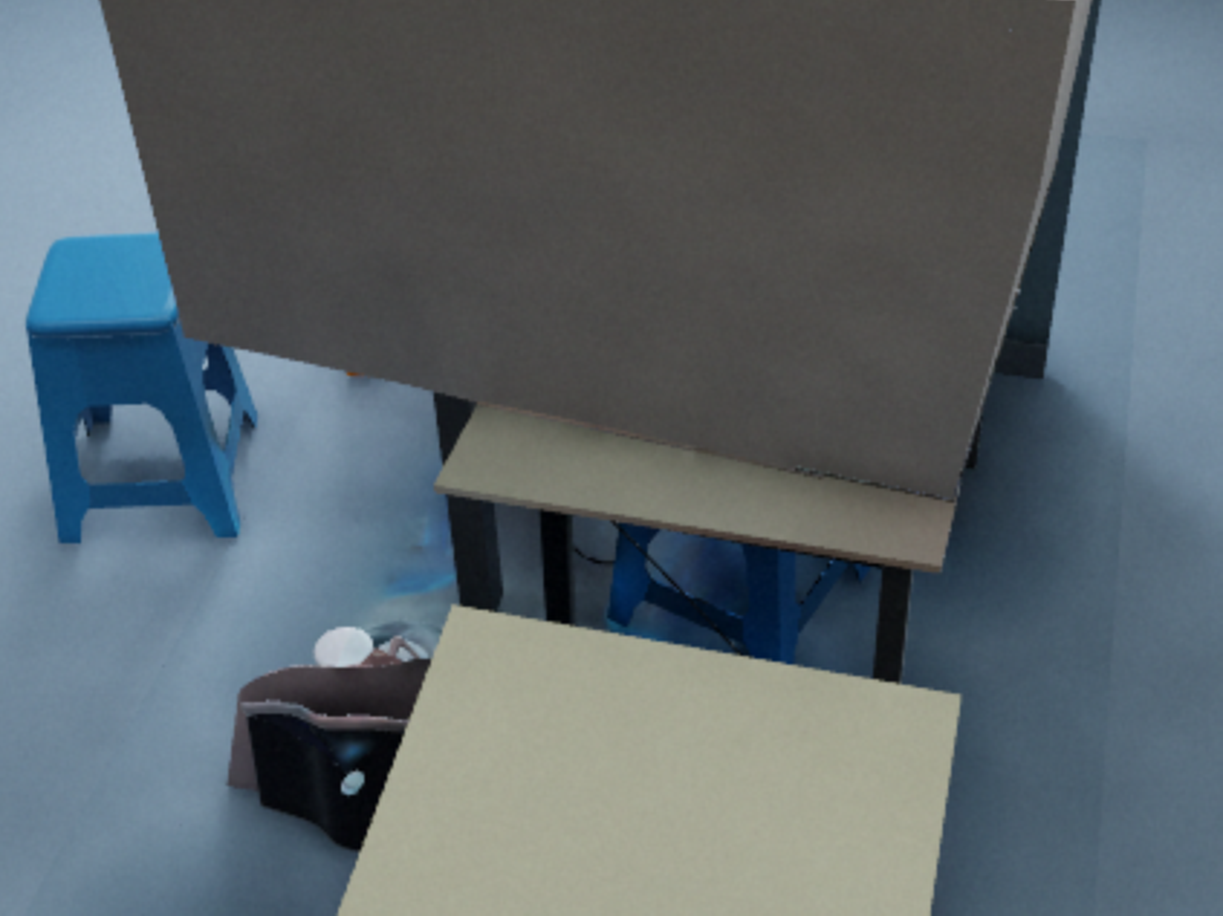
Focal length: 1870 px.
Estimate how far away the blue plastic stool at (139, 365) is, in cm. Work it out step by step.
True size ≈ 46.5 cm
Edges: (120, 234), (161, 505)
Apparent size = √((161 − 120)² + (505 − 234)²) = 274 px
Depth = focal length × true size ÷ apparent size = 1870 × 46.5 ÷ 274 = 317.4 cm
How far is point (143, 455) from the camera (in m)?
3.409
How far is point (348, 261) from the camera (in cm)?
228.8
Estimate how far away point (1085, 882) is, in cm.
258.1
